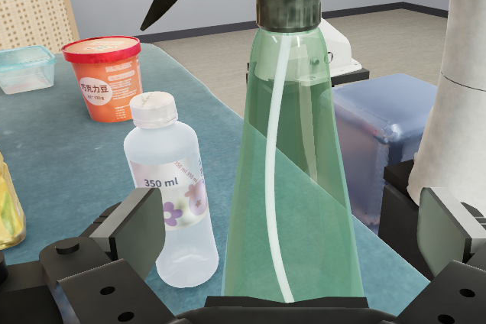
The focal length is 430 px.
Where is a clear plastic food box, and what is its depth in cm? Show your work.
Position in the image: (18, 85)
Endpoints: (22, 68), (26, 90)
Size in pixels = √((26 − 22)² + (90 − 68)²) = 22 px
Physical size ≈ 4.5 cm
Depth = focal length × physical size ÷ size in pixels = 430 × 4.5 ÷ 22 = 88.0 cm
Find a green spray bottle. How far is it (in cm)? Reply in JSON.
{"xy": [286, 175], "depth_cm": 20.1}
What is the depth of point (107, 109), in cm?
68.9
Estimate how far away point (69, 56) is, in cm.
64.4
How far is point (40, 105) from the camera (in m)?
0.78
